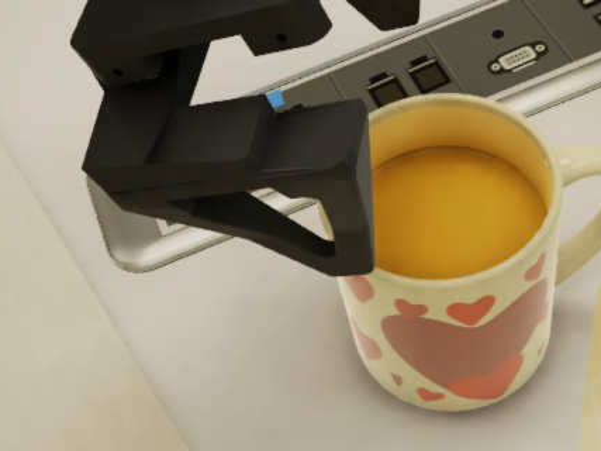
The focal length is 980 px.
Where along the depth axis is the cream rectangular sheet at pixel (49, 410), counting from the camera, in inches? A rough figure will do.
Around 16 inches.
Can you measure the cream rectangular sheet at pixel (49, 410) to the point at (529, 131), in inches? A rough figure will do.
9 inches
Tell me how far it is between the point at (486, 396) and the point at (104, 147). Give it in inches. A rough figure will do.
I'd say 8 inches.
